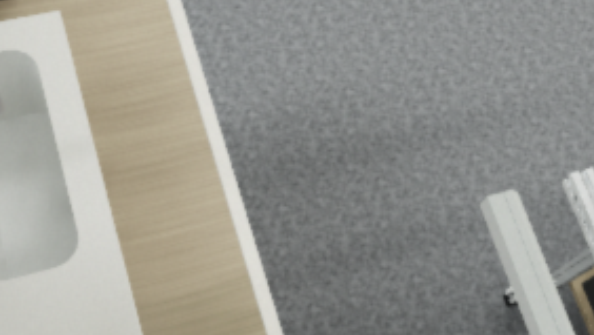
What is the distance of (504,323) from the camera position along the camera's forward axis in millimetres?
1181

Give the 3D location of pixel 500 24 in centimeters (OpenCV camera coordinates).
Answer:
(34.5, -24.3, 138.0)

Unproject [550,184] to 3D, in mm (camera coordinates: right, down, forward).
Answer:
(403, 27, 1275)

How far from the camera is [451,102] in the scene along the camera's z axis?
1.31 meters

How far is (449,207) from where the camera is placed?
1244mm

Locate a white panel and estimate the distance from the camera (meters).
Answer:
[192, 62], 0.750 meters

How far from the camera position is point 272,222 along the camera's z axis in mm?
1209

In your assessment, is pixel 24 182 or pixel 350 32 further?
pixel 350 32

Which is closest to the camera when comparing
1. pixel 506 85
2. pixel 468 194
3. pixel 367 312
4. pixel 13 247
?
pixel 13 247

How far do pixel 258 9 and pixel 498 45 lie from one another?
1.326 feet

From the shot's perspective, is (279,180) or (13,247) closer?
(13,247)

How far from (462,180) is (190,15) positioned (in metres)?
0.51

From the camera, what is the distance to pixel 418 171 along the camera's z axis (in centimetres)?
126.2

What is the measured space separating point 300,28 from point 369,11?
4.83 inches

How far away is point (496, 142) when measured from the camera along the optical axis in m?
1.29

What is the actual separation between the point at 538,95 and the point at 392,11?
0.915 feet

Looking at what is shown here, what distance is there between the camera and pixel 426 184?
1255mm

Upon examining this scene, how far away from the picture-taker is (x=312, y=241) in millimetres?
1204
